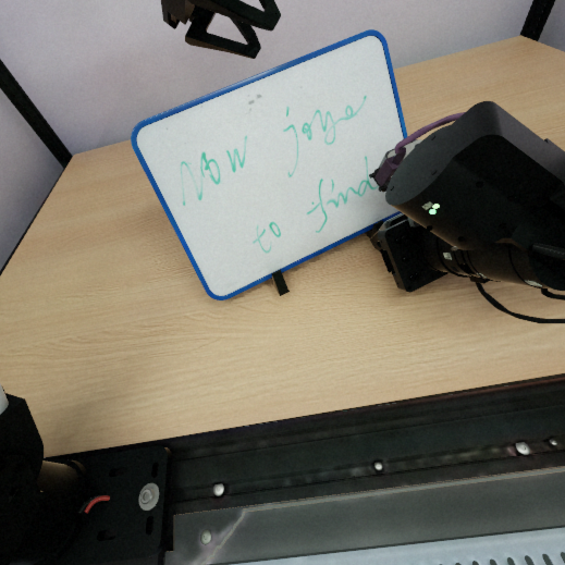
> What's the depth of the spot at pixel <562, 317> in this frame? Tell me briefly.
The camera is 318 millimetres from the spot at pixel <562, 317>.
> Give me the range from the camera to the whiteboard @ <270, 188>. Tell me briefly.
About 331 millimetres from the camera.
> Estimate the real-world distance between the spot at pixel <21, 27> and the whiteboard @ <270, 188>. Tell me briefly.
roughly 701 millimetres
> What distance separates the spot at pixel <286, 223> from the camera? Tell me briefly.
Somewhere near 350 millimetres.
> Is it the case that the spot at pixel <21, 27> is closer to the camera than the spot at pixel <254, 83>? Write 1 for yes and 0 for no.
0
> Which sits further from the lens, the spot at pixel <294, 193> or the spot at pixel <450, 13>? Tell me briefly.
The spot at pixel <450, 13> is more distant.
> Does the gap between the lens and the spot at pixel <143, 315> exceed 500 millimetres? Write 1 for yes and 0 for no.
0
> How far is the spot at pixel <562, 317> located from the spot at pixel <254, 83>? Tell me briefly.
My estimate is 378 millimetres.
